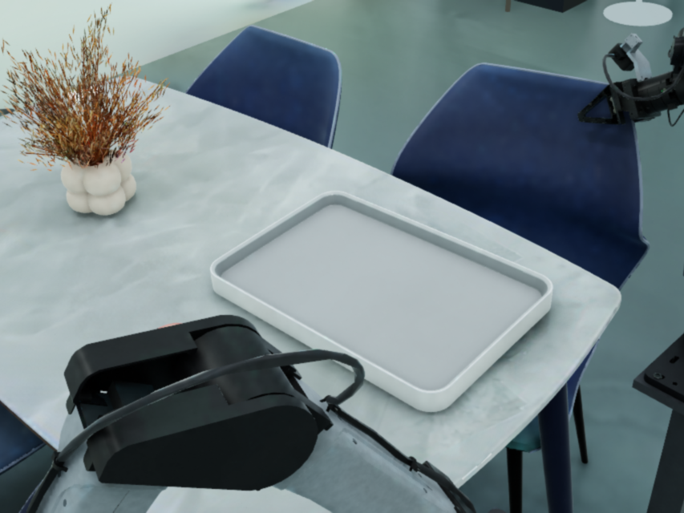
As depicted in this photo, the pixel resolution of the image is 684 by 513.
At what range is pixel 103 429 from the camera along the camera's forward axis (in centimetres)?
44.8

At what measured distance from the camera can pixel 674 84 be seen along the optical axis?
1284 mm

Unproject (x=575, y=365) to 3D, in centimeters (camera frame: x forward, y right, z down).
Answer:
(101.6, 27.5, 12.9)

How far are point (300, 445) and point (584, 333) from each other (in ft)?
2.140

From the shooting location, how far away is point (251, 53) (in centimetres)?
176.1

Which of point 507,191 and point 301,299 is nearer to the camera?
point 301,299

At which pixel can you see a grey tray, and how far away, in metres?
(427, 331), 1.052 metres

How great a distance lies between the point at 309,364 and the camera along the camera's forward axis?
1.037 meters

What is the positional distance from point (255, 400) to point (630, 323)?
1.872 meters

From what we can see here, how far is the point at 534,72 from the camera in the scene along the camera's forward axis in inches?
58.72

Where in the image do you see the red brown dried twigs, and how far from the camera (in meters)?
(95, 149), 1.237 meters

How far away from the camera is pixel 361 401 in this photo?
3.224ft

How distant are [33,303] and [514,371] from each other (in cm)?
64.6

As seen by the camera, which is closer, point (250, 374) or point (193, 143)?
point (250, 374)

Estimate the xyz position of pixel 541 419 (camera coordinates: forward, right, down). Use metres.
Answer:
(1.221, 0.283, 0.231)

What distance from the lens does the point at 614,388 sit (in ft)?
6.532

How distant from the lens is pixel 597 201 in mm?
1463

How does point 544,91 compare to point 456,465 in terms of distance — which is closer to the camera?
point 456,465

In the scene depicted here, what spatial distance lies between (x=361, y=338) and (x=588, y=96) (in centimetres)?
68.2
